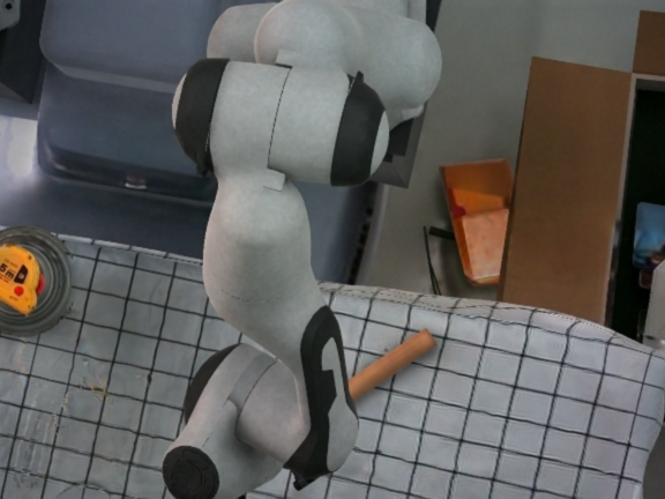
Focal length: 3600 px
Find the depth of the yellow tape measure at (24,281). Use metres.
~4.23 m
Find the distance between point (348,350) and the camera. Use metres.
~4.27 m
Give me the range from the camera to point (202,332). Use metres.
~4.29 m
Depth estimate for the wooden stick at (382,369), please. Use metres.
~4.24 m
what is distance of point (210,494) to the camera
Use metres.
~3.86 m
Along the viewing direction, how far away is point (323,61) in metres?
~3.65 m
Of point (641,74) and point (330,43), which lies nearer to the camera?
Point (330,43)
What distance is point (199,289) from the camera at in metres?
~4.29 m
